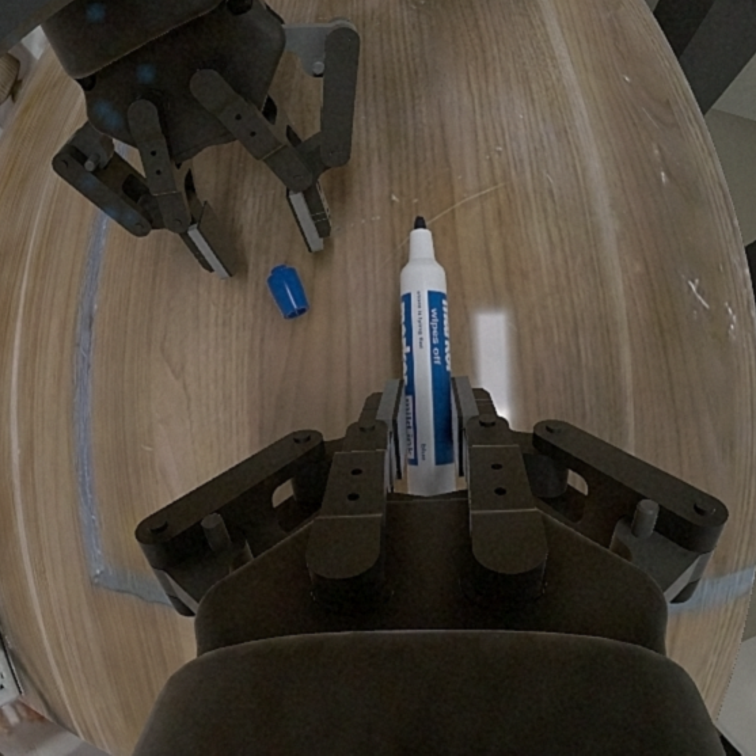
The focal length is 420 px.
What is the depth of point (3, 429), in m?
0.23
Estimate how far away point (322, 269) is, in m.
0.23
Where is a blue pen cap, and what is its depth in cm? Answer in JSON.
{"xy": [287, 300], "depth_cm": 21.0}
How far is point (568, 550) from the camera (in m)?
0.07
